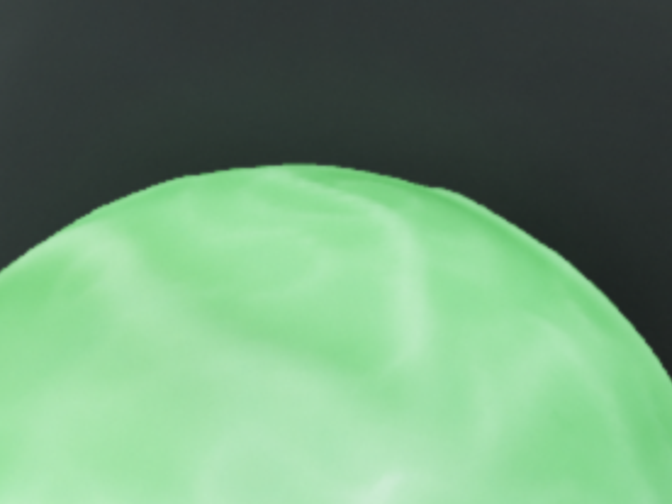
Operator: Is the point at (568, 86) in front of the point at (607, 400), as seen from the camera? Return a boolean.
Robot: false
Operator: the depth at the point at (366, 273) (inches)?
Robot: 4.9 in
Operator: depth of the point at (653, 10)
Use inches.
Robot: 7.0 in
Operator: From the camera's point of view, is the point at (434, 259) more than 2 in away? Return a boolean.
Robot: true
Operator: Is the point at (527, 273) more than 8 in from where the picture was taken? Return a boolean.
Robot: false
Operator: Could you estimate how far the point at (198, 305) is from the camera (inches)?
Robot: 4.8 in
